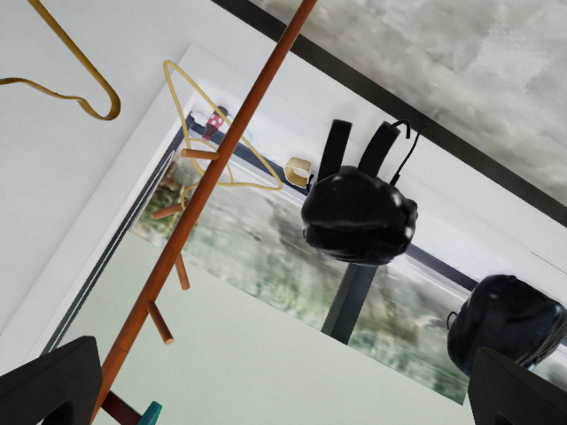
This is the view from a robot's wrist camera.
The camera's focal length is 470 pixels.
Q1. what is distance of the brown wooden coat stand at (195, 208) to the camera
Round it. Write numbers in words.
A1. three feet

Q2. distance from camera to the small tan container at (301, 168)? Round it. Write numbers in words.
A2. six feet

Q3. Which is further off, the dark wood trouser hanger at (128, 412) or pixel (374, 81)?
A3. pixel (374, 81)

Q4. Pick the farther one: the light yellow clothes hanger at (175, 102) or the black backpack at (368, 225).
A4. the black backpack

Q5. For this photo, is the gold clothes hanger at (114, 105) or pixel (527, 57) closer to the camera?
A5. the gold clothes hanger at (114, 105)

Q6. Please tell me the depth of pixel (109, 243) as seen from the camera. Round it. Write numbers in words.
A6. five feet

